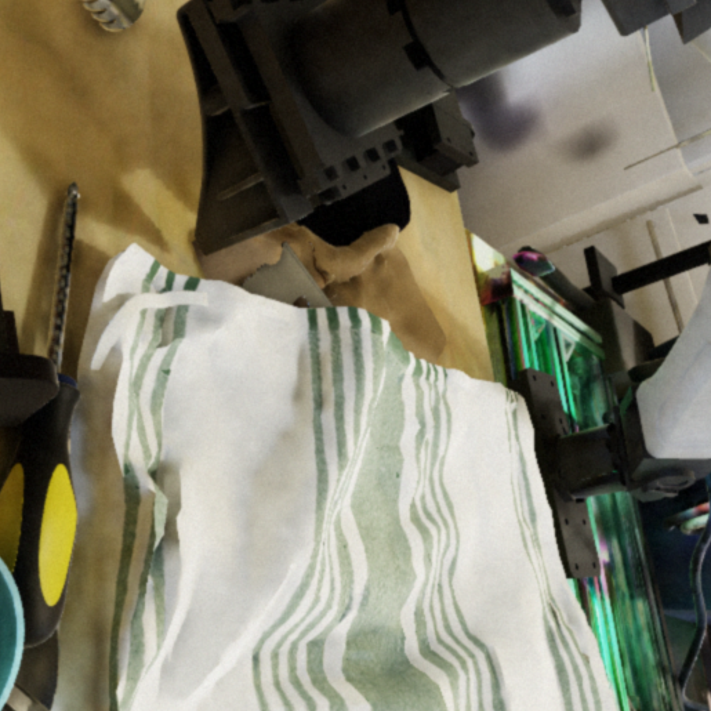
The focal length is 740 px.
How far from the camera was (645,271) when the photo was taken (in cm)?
113.4

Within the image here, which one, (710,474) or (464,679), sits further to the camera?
(710,474)

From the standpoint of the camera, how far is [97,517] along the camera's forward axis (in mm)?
297

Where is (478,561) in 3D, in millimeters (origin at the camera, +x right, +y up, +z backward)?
(85, -142, -517)

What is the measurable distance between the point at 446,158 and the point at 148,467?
404 mm

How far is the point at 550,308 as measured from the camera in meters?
0.881

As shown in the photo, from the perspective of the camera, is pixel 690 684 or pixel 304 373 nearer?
pixel 304 373

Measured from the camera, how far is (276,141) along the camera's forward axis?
12.62 inches

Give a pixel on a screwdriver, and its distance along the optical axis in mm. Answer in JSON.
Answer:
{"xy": [47, 500], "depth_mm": 263}

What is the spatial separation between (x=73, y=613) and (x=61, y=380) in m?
0.088

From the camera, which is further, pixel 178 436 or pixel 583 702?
pixel 583 702

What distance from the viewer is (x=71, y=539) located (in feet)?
0.881

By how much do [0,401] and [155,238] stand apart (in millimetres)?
145

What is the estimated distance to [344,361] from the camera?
0.398 meters

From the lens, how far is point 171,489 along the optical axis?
1.032ft

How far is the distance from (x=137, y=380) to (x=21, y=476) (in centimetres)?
7.6

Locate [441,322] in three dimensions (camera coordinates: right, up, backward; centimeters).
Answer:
(6.8, 2.7, -58.9)

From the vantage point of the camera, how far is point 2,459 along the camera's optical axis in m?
0.284
